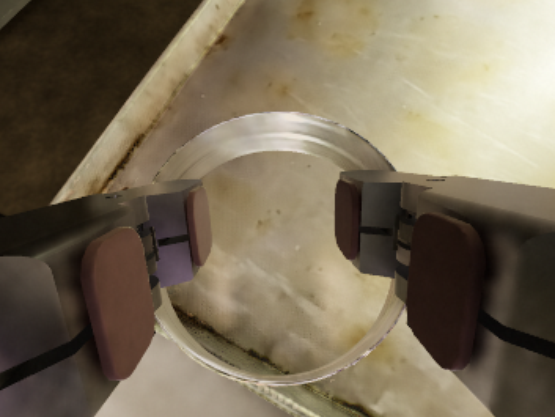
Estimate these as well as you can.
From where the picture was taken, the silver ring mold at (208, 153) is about 17 cm away.
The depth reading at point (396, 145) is 28 cm.
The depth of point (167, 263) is 11 cm.
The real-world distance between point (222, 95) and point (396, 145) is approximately 16 cm.
